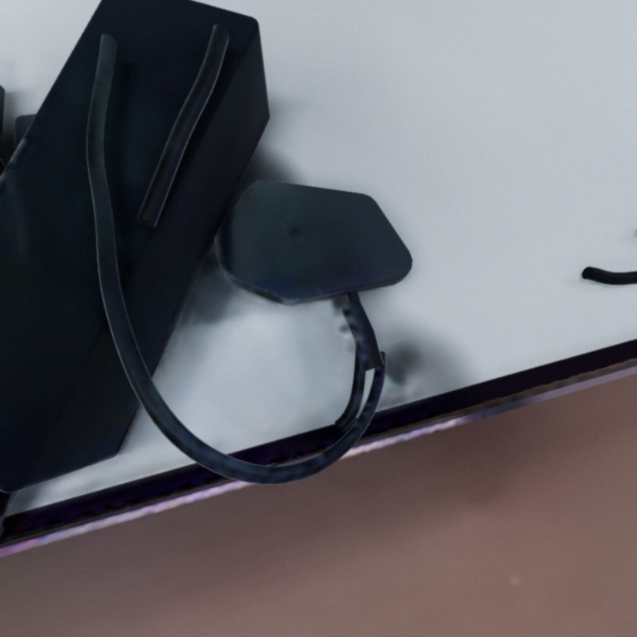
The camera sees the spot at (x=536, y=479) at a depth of 161mm.
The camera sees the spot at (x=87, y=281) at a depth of 116mm.
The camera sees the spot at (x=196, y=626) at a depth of 142mm.
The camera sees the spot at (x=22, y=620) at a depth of 140mm.
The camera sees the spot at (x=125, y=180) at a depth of 126mm.
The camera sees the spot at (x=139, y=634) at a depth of 141mm.
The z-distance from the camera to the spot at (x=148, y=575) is 145mm.
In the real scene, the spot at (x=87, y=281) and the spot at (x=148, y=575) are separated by 132mm, point to point.
